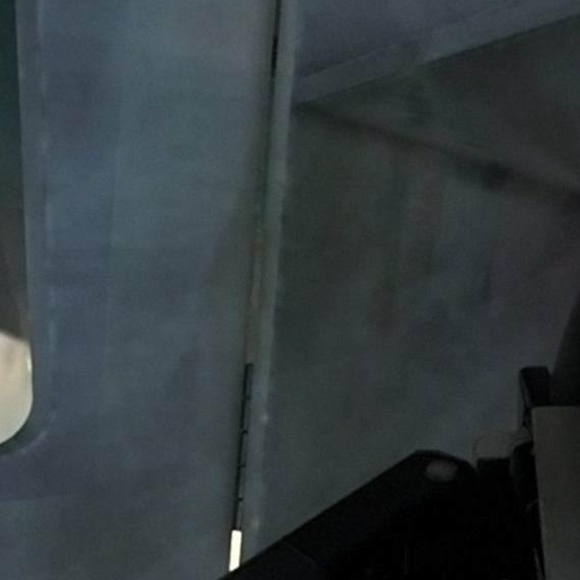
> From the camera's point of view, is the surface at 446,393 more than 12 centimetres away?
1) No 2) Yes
2
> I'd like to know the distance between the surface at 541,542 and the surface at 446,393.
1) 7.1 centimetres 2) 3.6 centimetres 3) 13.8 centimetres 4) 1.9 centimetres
3
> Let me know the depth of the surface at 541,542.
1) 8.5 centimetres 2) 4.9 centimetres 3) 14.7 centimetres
1
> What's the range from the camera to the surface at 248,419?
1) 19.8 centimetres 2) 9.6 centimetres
1
